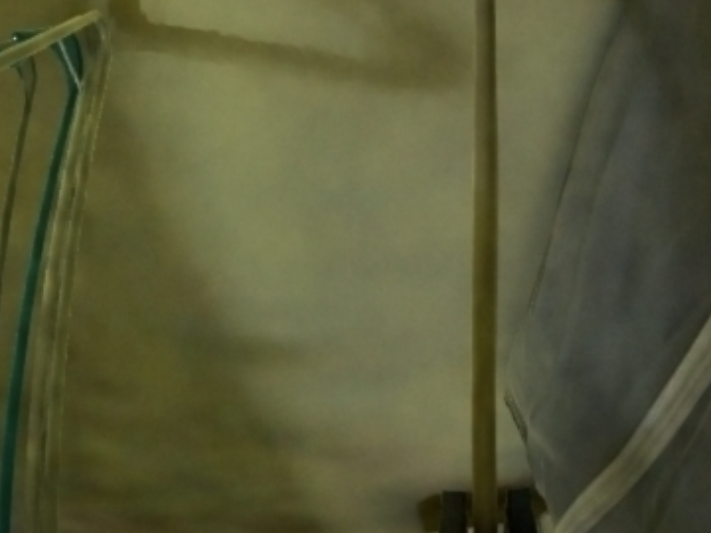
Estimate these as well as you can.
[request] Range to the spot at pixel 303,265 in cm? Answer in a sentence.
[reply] From the lens, the spot at pixel 303,265 is about 76.3 centimeters away.
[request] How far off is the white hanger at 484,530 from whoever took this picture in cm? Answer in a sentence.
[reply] Measured from the camera, the white hanger at 484,530 is 17.7 centimeters away.
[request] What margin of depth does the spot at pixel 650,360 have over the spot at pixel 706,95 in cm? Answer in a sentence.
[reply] Depth-wise, the spot at pixel 650,360 exceeds the spot at pixel 706,95 by 10.9 centimeters.
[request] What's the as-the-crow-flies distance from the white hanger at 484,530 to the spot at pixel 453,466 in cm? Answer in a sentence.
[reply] A straight line from the white hanger at 484,530 to the spot at pixel 453,466 would be 106.5 centimeters long.
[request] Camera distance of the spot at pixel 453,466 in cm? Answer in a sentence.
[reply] The spot at pixel 453,466 has a depth from the camera of 120.1 centimeters.
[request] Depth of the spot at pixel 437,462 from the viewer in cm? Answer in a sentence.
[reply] The spot at pixel 437,462 has a depth from the camera of 118.5 centimeters.
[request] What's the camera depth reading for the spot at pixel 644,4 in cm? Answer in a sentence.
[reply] The spot at pixel 644,4 is at a depth of 47.5 centimeters.
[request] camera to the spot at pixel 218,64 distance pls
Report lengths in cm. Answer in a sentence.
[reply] The spot at pixel 218,64 has a depth from the camera of 56.1 centimeters.
